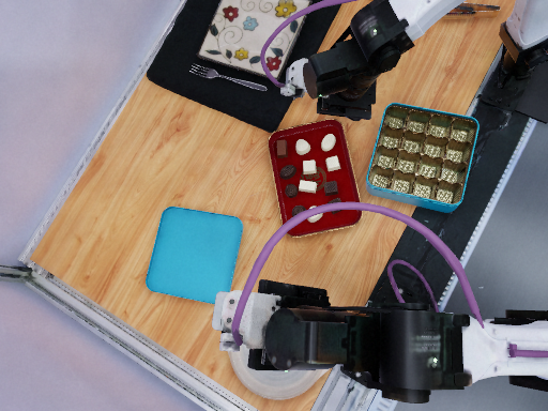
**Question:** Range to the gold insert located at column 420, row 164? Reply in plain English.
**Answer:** The gold insert located at column 420, row 164 has a depth from the camera of 91.5 cm.

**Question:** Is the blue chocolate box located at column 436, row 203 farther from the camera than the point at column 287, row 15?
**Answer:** no

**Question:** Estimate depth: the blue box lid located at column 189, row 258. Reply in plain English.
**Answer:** From where the picture was taken, the blue box lid located at column 189, row 258 is about 99.1 cm away.

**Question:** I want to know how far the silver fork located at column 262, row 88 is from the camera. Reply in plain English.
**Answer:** The silver fork located at column 262, row 88 sits 105.1 cm from the camera.

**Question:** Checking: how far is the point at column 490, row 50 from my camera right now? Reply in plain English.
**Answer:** The point at column 490, row 50 sits 98.4 cm from the camera.

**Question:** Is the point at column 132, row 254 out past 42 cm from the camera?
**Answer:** yes

